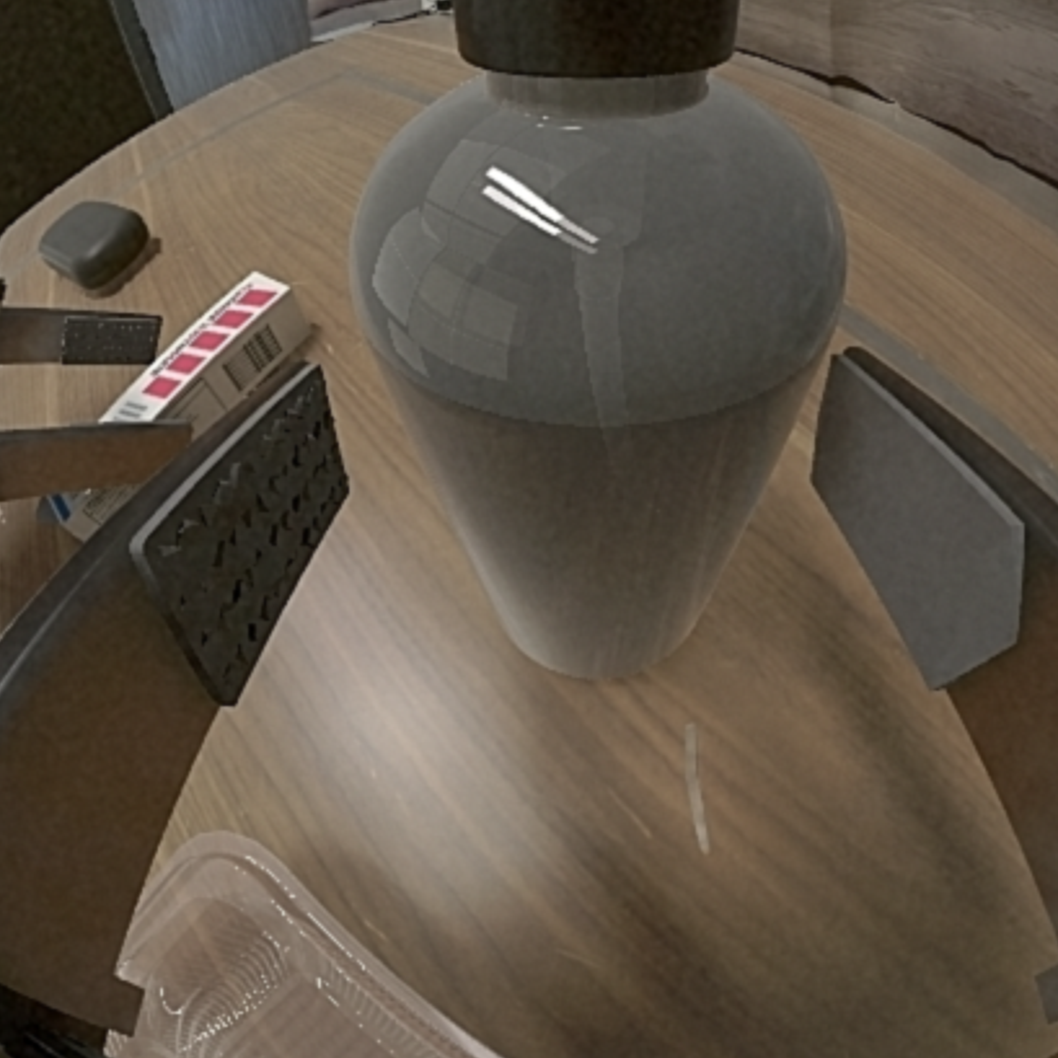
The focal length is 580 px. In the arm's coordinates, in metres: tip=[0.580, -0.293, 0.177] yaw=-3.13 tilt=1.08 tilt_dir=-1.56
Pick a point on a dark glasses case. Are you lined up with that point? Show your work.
Dark glasses case: at (94, 257)
Where the gripper would land if lowered vertically: (586, 607)
Offset right in the image ≈ -0.324 m
Offset up in the image ≈ 0.217 m
Image right, in the arm's axes = (cos(yaw), sin(yaw)) = (cos(-3.13), sin(-3.13)) = (-1.000, -0.012)
Image up, in the arm's axes = (-sin(yaw), cos(yaw)) = (0.012, -1.000)
Move = offset right · image right + offset up · image up = -0.324 · (-1.000, -0.012) + 0.217 · (0.012, -1.000) = (0.327, -0.213) m
New position = tip + move = (0.580, -0.293) + (0.327, -0.213) = (0.907, -0.506) m
Distance to move = √(0.327² + (-0.213)²) = 0.390 m
Lined up (within 0.02 m)? 0.390 ≥ 0.02, so no
